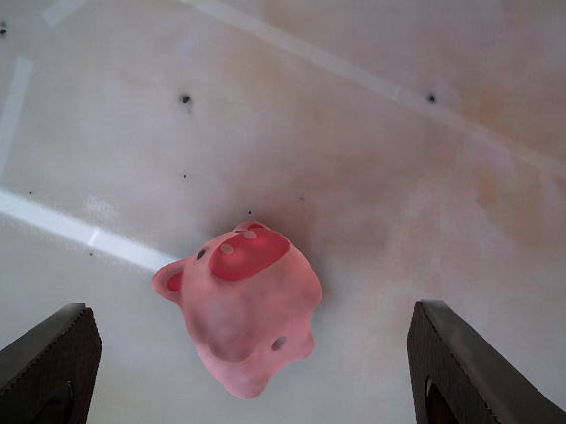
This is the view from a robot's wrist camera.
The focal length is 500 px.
**Question:** How much further away from here is the spot at (366, 285) than the spot at (478, 365)?
**Answer:** It's 7.1 centimetres farther away.

**Question:** which is nearer, the spot at (280, 260) or the spot at (70, 158)
**Answer:** the spot at (280, 260)

**Question:** how much further is the spot at (549, 249) than the spot at (191, 0) from the cam
**Answer:** Estimated 2.1 centimetres.

**Question:** How far from the camera would you say the spot at (117, 36) is?
**Answer:** The camera is 11.9 centimetres from the spot at (117, 36).

**Question:** What's the length of the vector from the spot at (70, 158) to the spot at (117, 36)?
**Answer:** Roughly 3.3 centimetres.

